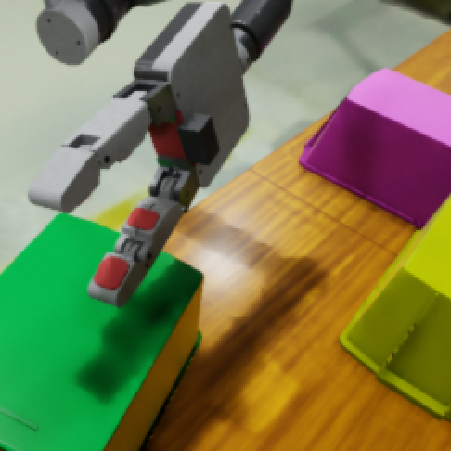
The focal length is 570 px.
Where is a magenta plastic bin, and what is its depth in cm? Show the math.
Location: (383, 151)
Edges: (385, 211), (444, 93)
Size in the image = √((444 - 385)² + (211 - 93)²) = 132 px
Actual size ≈ 23.7 cm
Distance from the camera = focal length · actual size / size in the image = 570 · 23.7 / 132 = 102.3 cm
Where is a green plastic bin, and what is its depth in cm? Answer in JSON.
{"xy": [93, 372], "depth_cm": 52.6}
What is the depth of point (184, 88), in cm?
50.9
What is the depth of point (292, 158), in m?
1.059
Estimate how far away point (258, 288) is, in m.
0.823
